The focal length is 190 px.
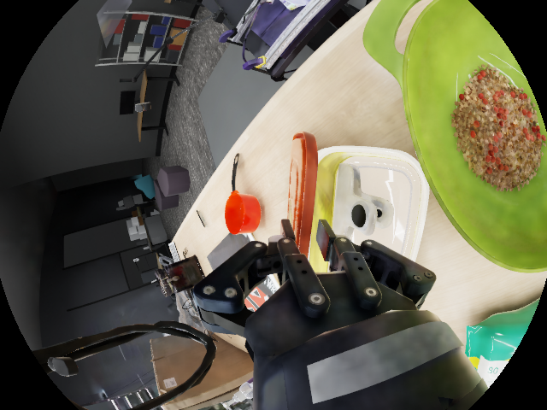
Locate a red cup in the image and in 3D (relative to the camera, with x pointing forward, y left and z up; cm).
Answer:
(242, 217), at (37.6, 6.1, -2.4)

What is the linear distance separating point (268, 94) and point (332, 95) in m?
1.59

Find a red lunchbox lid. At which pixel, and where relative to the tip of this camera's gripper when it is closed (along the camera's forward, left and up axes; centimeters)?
(305, 202), offset (-1.0, -0.1, 2.3)

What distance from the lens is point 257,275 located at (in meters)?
0.12

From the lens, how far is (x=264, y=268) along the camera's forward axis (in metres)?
0.12

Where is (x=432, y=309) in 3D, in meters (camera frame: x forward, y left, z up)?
(0.155, -0.192, -0.126)

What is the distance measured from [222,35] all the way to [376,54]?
0.69m

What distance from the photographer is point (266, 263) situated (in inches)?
4.65

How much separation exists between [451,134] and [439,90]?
40 millimetres

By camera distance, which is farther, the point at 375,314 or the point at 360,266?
the point at 360,266

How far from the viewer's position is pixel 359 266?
0.09 m

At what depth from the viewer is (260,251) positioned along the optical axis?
11.3 centimetres

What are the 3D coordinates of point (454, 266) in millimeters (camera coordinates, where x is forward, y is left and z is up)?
(136, -192, -65)

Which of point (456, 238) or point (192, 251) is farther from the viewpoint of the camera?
point (192, 251)

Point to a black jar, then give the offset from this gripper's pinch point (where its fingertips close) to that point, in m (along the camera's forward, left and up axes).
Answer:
(173, 273), offset (0.442, 0.388, -0.228)

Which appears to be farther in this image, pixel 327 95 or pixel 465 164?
pixel 327 95

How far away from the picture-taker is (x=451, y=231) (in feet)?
0.45

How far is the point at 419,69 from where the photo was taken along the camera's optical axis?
3.59 inches

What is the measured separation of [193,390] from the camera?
36.3cm

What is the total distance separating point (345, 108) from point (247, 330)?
22.9 cm
